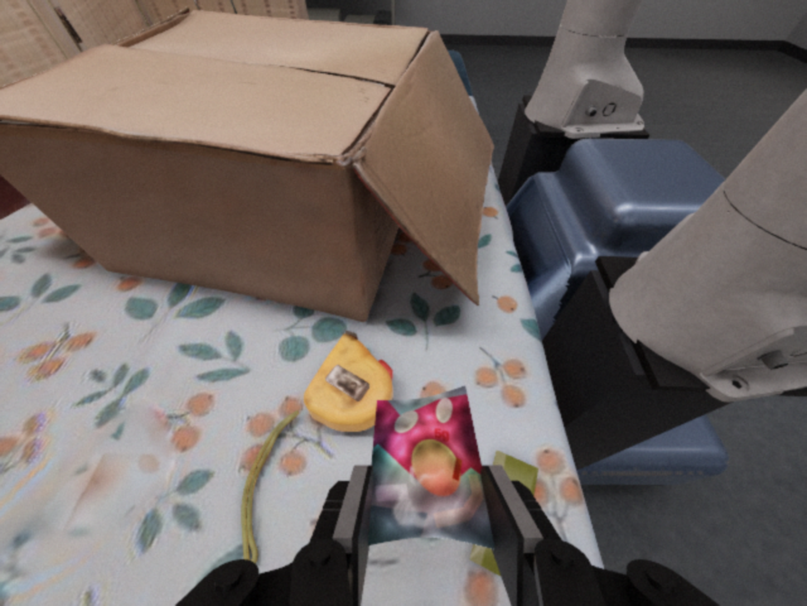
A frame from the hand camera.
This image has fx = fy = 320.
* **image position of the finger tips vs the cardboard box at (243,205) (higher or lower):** lower
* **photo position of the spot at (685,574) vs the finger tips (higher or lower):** lower
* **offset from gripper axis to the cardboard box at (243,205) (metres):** left by 0.133 and up by 0.139
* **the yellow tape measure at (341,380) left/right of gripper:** left
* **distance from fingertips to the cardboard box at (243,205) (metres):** 0.239
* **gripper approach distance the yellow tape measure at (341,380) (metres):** 0.151
